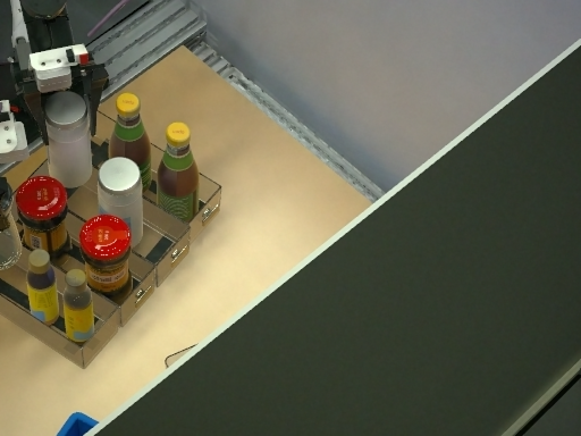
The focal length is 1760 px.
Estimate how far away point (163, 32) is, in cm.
265.1
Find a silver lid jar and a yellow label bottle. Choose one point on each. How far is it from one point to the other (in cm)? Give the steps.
Silver lid jar: pixel (73, 151), depth ≈ 231.7 cm
Yellow label bottle: pixel (47, 292), depth ≈ 228.2 cm
Gap in the image plane ≈ 18.6 cm
Depth gap = 231.7 − 228.2 = 3.5 cm
Straight-line distance = √(gap in the image plane² + depth gap²) = √(18.6² + 3.5²) = 18.9 cm
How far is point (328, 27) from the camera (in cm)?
242.8
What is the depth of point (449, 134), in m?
2.358
